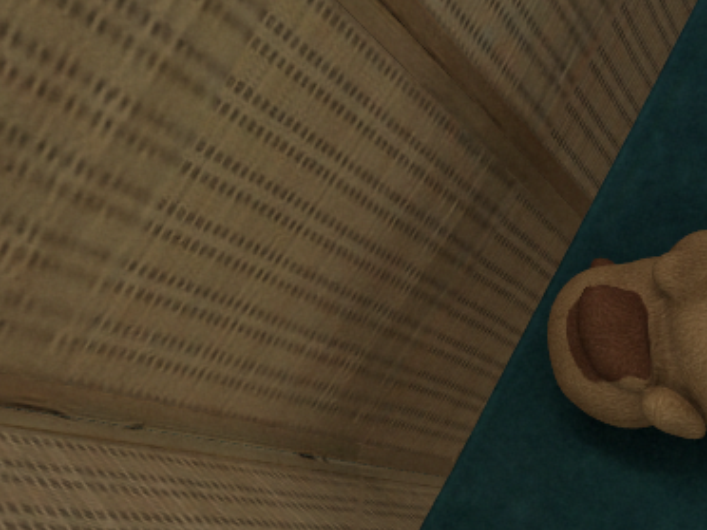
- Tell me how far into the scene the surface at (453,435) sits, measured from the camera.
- roughly 131.9 cm
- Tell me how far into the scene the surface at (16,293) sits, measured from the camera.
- roughly 67.8 cm
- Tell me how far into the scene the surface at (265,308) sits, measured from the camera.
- roughly 87.6 cm
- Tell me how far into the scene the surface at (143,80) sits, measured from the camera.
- roughly 65.0 cm
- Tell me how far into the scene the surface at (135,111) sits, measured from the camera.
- roughly 66.0 cm
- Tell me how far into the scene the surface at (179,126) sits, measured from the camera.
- roughly 69.3 cm
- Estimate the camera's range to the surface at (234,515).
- roughly 79.8 cm
